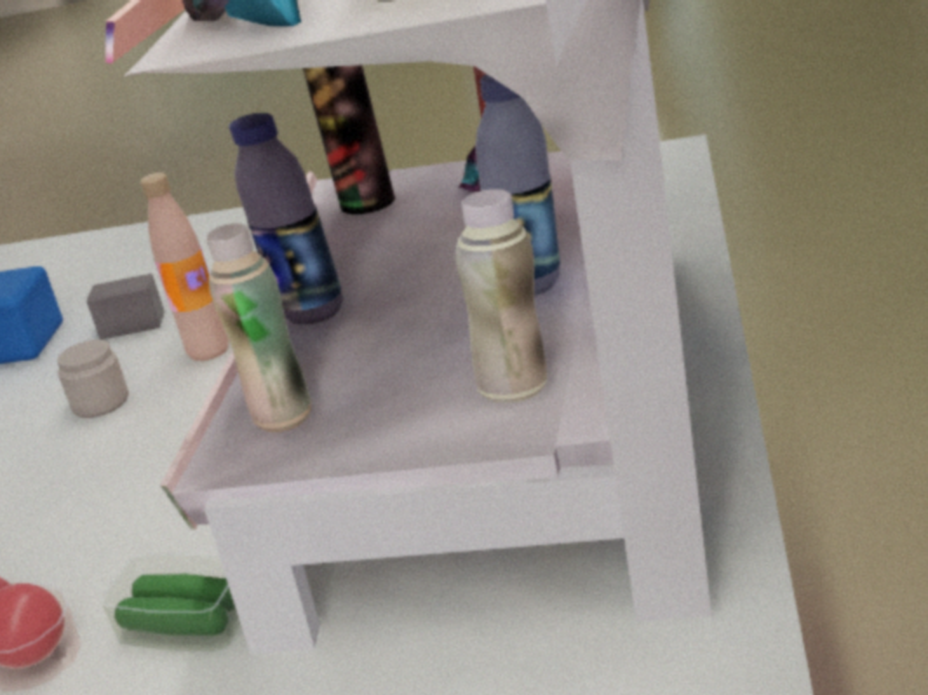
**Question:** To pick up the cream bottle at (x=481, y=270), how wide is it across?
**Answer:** Approximately 5 cm

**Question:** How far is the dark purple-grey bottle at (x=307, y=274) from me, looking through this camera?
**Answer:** Approximately 129 cm

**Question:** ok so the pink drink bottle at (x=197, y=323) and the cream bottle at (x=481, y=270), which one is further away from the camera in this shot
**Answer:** The pink drink bottle

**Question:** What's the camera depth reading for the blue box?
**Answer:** Approximately 176 cm

